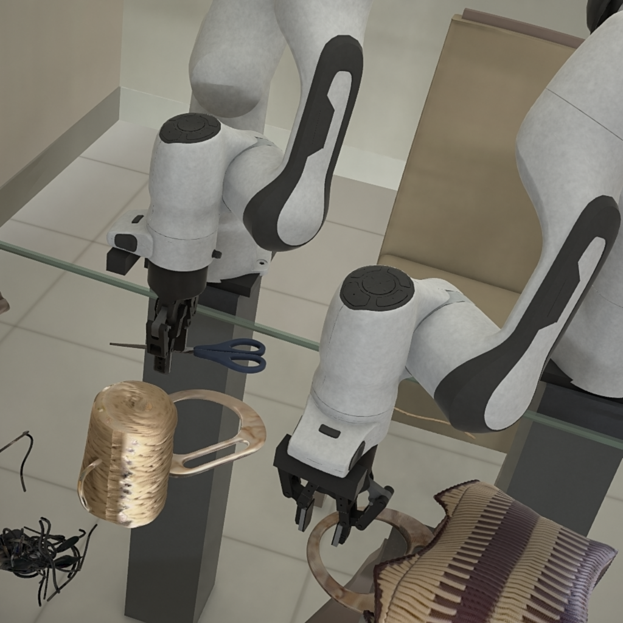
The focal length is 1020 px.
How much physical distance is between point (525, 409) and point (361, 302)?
19.5 centimetres

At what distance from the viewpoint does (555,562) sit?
1028 millimetres

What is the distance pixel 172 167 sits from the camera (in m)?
1.16

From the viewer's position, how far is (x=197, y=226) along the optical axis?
1.21 metres

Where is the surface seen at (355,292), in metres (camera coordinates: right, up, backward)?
(0.041, 0.018, -0.958)

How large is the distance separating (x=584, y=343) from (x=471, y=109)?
0.89 metres

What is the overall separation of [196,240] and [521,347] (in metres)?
0.45

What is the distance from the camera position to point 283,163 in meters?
1.16

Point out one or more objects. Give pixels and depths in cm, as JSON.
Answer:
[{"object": "scissors", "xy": [210, 352], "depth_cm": 139.6}, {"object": "marbled ring handle", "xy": [250, 424], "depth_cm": 129.3}]

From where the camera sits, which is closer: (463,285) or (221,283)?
(221,283)

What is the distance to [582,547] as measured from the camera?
1.06 metres

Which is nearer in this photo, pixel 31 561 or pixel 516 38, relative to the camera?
pixel 31 561

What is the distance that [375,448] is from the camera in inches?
41.84

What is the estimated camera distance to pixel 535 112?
968mm

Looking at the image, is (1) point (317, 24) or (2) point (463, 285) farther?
(2) point (463, 285)

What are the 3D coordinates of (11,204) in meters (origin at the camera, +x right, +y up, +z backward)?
(-0.921, 0.328, -3.124)

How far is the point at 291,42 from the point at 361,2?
0.09 metres

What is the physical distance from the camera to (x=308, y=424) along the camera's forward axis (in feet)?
3.31
